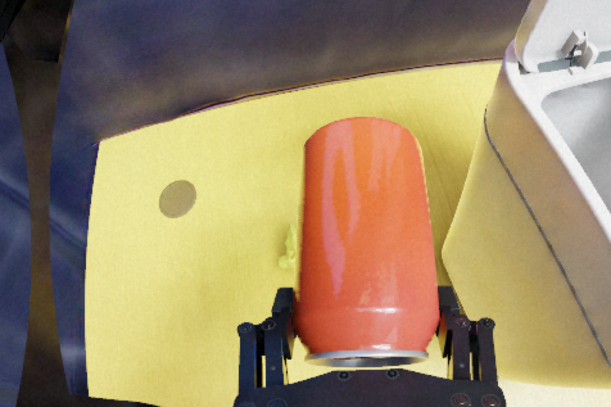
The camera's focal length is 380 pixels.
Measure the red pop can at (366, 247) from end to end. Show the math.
Real span ≈ 12.2 cm
Endpoints: (366, 117), (366, 366)
Apparent span = 366 - 117 = 249 px
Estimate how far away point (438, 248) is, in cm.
45.2
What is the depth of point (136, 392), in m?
0.38
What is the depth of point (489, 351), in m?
0.13
